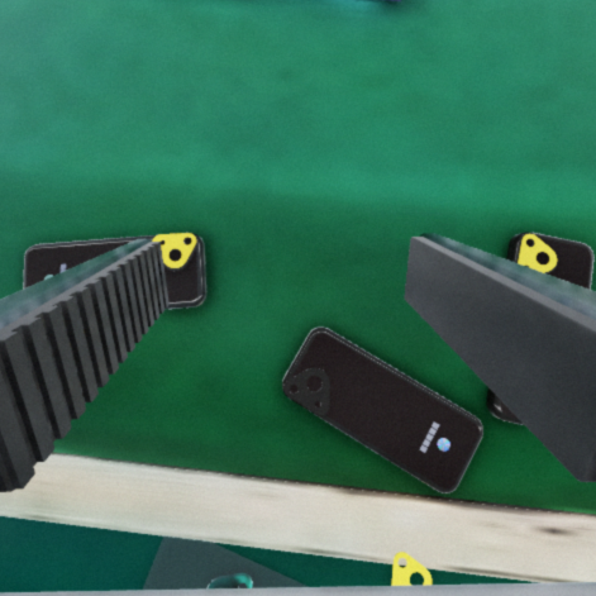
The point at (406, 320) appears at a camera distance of 208 mm.
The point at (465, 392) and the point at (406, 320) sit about 54 mm from each other.
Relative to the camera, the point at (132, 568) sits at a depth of 194 mm.
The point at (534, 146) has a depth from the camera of 215 mm.
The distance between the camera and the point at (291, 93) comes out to 209 mm.
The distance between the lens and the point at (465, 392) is 208 mm.
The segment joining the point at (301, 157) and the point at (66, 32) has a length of 195 mm.
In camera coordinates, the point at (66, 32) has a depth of 204 mm.
